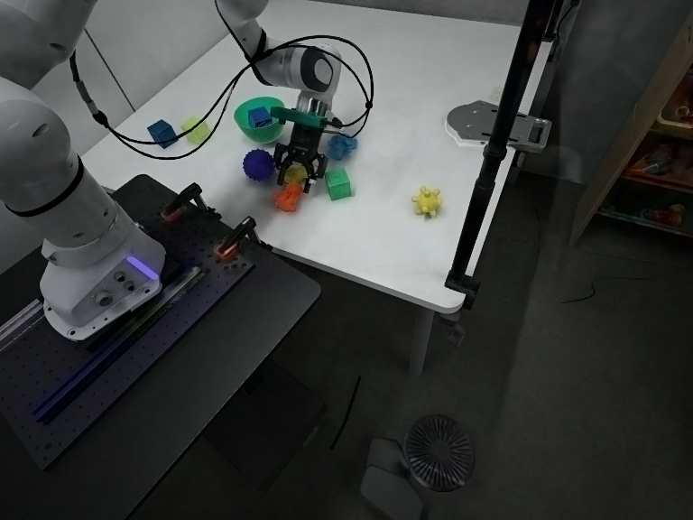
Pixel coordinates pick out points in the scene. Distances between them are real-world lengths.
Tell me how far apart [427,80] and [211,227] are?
876mm

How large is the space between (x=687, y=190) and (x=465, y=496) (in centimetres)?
132.6

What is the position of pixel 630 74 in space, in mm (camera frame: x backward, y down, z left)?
(-1499, -713, -1091)

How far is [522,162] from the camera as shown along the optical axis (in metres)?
1.084

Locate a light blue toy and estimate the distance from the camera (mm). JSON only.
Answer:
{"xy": [350, 144], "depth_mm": 1096}

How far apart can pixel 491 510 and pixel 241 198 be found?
1209mm

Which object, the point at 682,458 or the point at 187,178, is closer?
the point at 187,178

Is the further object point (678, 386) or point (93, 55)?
point (678, 386)

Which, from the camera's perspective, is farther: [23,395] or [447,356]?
[447,356]

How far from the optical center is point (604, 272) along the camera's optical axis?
165.4cm

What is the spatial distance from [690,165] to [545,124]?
31.58 inches

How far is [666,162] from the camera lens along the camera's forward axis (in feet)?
4.787

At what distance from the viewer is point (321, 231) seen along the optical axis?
956mm

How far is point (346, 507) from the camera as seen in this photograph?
1.251 m

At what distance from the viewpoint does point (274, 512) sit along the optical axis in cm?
126.1

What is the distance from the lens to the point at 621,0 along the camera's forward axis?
1.342 metres

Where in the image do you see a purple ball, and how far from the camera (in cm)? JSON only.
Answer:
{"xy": [263, 167], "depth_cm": 101.7}

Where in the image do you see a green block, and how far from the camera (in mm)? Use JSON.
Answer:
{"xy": [341, 183], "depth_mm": 969}

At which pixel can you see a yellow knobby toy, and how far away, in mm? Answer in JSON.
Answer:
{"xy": [428, 206], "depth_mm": 923}

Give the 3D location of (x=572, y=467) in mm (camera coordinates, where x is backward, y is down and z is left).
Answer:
(-1261, 670, -732)

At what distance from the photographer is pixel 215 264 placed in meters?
0.779

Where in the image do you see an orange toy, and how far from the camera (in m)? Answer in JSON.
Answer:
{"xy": [288, 202], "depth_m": 0.974}
